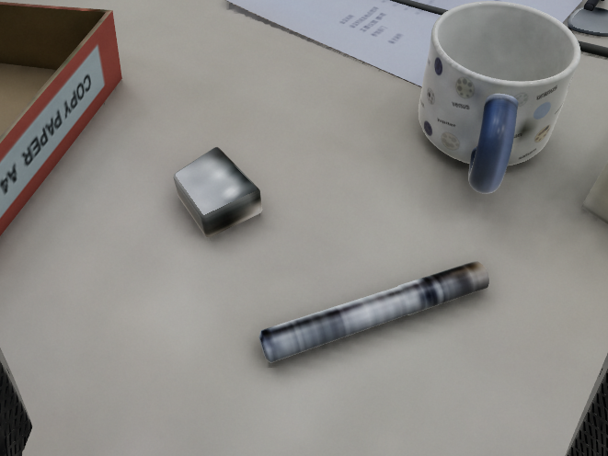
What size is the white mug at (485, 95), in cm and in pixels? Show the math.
Physical size ≈ 12.1 cm
Endpoints: (461, 160), (521, 4)
Apparent size = sqrt((521 - 461)^2 + (160 - 4)^2) = 167 px
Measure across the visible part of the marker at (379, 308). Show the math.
Physical size ≈ 14.2 cm
Endpoints: (261, 348), (487, 272)
Apparent size = sqrt((487 - 261)^2 + (348 - 272)^2) = 238 px
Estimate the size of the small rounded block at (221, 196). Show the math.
Physical size ≈ 5.8 cm
Endpoints: (196, 159), (239, 223)
Apparent size = sqrt((239 - 196)^2 + (223 - 159)^2) = 77 px
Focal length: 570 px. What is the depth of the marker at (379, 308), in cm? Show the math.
Distance from the camera = focal length * physical size / apparent size = 570 * 14.2 / 238 = 34.0 cm
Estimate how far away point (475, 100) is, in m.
0.373
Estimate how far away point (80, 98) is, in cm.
45.5
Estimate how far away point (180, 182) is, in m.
0.395
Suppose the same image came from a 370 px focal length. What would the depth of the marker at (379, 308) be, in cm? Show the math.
Distance from the camera = focal length * physical size / apparent size = 370 * 14.2 / 238 = 22.1 cm
